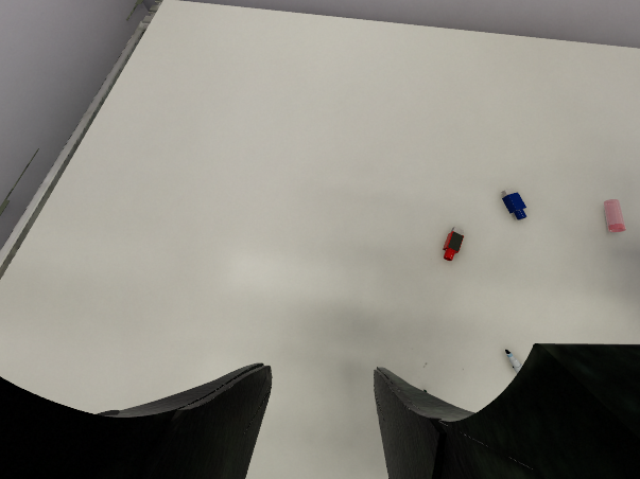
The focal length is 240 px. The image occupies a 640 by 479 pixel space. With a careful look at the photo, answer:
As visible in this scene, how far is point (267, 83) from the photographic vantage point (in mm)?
348

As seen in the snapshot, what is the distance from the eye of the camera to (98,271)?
28.4cm

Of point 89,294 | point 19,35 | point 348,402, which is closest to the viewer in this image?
point 348,402

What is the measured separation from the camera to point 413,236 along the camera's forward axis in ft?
0.887

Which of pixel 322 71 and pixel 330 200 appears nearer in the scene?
pixel 330 200

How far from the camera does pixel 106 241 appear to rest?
11.57 inches

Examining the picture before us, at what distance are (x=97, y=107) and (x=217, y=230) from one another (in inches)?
11.36

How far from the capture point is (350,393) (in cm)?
23.3

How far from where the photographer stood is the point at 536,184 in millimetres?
277

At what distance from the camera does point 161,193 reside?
1.007 feet

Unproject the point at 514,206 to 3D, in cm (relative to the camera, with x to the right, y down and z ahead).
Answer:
(23.6, -4.2, 26.0)

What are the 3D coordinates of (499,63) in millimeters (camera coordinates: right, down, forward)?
(291, -284, 336)

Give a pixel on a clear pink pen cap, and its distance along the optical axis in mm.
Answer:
(611, 213), 251 mm

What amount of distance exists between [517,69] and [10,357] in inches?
28.65

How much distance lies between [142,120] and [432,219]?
1.350 ft

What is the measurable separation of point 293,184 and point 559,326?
1.103 ft

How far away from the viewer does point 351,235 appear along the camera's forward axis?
0.905ft

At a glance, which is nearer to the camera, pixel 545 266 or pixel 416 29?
pixel 545 266
